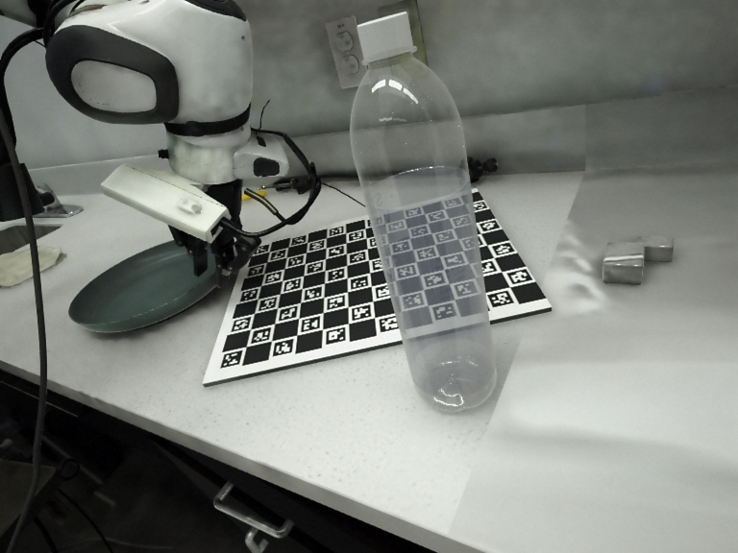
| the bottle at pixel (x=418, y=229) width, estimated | 69 millimetres |
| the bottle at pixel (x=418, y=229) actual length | 262 millimetres |
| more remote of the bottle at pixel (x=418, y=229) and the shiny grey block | the shiny grey block |
